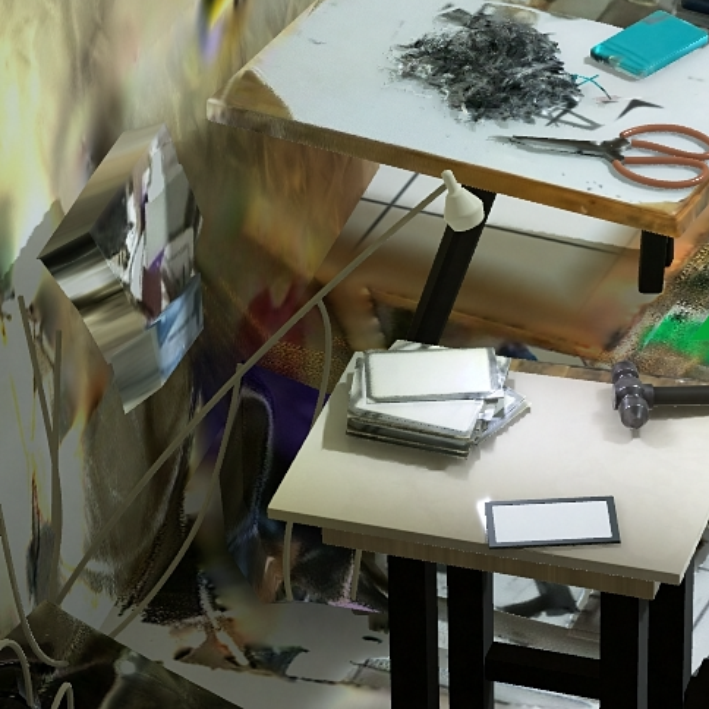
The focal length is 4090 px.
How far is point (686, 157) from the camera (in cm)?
385.5
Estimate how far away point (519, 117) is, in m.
3.923
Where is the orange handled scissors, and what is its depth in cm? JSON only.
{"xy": [574, 145], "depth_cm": 386.9}
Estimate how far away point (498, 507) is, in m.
3.572
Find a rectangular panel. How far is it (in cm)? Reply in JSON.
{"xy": [542, 519], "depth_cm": 355.7}
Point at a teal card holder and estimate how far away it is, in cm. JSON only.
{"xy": [626, 49], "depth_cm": 401.2}
